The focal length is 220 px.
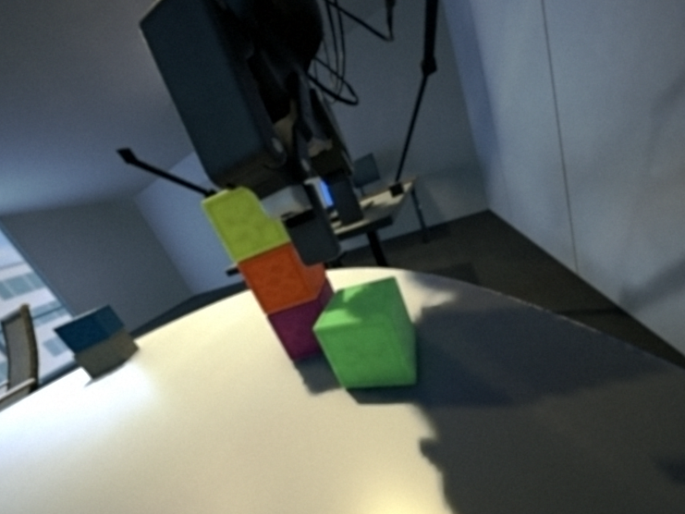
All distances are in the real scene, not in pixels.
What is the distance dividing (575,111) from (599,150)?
0.194 metres

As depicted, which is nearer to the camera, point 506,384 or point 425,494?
point 425,494

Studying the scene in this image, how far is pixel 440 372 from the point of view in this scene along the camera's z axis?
0.143 meters

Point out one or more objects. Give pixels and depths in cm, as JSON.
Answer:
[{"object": "gray cube", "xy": [114, 347], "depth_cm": 40.3}, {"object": "orange cube", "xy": [275, 292], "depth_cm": 19.3}, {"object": "green cube", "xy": [352, 320], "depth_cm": 13.7}, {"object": "dark blue cube", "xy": [97, 324], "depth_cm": 39.1}]

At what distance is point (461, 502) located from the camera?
8.7cm

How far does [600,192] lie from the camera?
32.85 inches

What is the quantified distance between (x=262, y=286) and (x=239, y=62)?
0.154 m

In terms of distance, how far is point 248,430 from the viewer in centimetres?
16.1

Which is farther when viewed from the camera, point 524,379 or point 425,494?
point 524,379

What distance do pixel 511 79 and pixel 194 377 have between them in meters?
1.948

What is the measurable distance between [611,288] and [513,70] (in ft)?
4.073

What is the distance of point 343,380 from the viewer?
0.157 meters

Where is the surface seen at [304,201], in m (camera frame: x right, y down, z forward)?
(-0.017, -0.024, 0.096)

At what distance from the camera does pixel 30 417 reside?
34.9 cm

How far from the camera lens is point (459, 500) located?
8.8 cm

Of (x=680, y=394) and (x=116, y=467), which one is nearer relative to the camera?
(x=680, y=394)

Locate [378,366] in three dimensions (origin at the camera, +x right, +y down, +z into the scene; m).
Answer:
(0.023, 0.071, 0.143)

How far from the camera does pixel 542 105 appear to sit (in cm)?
105.2
